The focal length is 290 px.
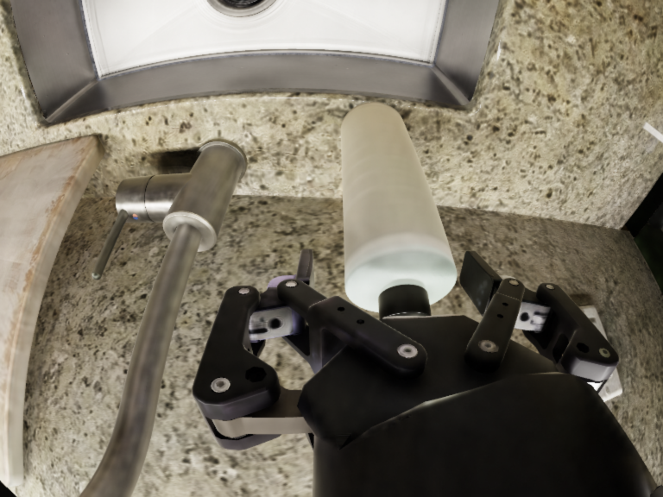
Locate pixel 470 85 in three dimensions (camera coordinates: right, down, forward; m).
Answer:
(0.142, -0.167, 0.247)

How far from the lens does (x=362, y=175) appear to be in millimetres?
177

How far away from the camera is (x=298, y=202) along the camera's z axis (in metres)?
0.33

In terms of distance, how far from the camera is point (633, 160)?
0.806ft

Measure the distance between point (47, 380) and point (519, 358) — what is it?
0.35 metres

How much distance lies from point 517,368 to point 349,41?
39.7cm

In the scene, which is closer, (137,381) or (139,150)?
(137,381)

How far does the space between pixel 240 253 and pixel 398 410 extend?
0.24 metres

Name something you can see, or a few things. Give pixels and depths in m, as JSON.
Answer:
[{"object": "faucet", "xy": [133, 445], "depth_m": 0.110}, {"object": "white soap bottle", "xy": [394, 211], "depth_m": 0.148}]

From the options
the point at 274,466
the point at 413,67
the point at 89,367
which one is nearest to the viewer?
the point at 274,466

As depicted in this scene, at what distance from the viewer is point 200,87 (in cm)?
25.4

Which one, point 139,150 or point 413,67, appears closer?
point 139,150

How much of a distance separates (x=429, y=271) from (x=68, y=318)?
0.33 metres

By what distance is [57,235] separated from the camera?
195mm

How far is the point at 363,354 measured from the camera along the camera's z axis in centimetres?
8.0

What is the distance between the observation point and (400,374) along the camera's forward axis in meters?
0.07

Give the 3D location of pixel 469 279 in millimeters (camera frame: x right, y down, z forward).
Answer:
(77, 18, 151)

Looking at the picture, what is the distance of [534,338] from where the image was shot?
0.11 meters
